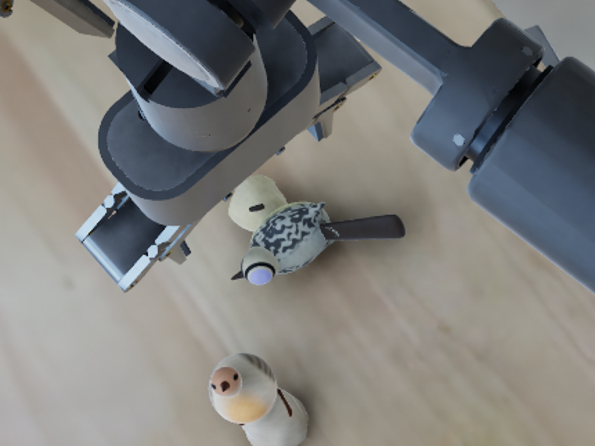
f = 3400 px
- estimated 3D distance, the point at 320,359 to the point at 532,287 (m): 0.10
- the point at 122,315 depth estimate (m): 1.55
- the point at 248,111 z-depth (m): 1.23
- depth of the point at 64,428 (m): 1.54
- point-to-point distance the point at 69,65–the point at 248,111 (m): 0.40
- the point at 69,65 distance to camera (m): 1.62
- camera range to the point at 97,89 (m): 1.61
